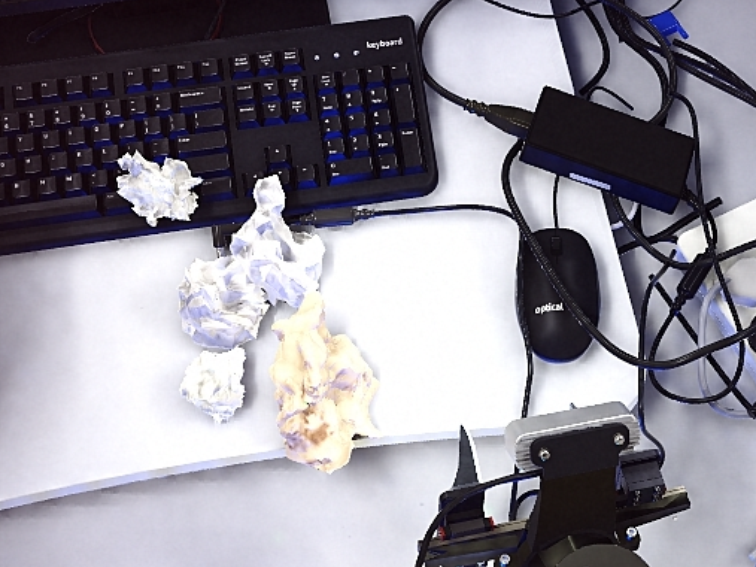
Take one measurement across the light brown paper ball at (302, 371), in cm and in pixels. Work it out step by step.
Physical size ≈ 10.4 cm
Edges: (272, 325), (352, 448)
Apparent size = √((352 − 272)² + (448 − 325)²) = 147 px
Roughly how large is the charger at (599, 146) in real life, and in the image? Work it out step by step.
Physical size ≈ 12.8 cm
Edges: (531, 122), (687, 178)
Apparent size = √((687 − 531)² + (178 − 122)²) = 166 px
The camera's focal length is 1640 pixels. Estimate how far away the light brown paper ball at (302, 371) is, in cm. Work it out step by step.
Distance = focal length × physical size / apparent size = 1640 × 10.4 / 147 = 116.0 cm
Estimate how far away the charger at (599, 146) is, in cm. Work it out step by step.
Distance = focal length × physical size / apparent size = 1640 × 12.8 / 166 = 126.5 cm
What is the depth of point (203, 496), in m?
1.198
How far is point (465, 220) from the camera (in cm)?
125.6
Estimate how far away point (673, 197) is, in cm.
125.6
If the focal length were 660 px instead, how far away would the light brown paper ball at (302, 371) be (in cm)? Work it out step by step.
Distance = focal length × physical size / apparent size = 660 × 10.4 / 147 = 46.7 cm
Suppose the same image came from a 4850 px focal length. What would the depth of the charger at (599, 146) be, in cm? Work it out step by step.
Distance = focal length × physical size / apparent size = 4850 × 12.8 / 166 = 374.0 cm
